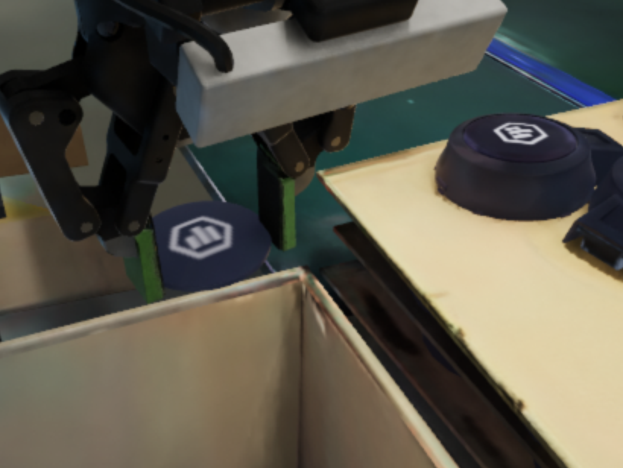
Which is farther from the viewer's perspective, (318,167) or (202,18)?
(318,167)

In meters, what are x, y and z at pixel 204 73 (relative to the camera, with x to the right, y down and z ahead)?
(-0.022, -0.033, 0.153)

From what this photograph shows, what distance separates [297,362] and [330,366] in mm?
54

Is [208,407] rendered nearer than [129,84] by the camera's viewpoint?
No

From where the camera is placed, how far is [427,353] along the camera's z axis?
1.431ft

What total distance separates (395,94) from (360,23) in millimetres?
677

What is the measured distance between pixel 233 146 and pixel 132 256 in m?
0.45

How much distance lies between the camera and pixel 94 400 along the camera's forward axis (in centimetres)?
43.1

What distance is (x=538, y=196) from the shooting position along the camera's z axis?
0.42 meters

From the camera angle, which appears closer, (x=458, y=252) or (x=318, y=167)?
(x=458, y=252)

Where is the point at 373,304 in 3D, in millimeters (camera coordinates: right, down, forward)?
(39, 46, 474)

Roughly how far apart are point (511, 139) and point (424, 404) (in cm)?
16.7

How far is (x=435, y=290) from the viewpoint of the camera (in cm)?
37.8

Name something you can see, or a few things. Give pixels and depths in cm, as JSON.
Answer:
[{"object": "dark cap", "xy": [198, 256], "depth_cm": 32.4}, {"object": "dark housing", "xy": [619, 218], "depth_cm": 39.3}, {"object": "dark round casing", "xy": [494, 137], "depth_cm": 44.7}]

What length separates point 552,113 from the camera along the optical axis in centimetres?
79.1

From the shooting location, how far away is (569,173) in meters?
0.42

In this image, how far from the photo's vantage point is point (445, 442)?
1.384 ft

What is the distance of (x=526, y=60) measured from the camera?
90.3cm
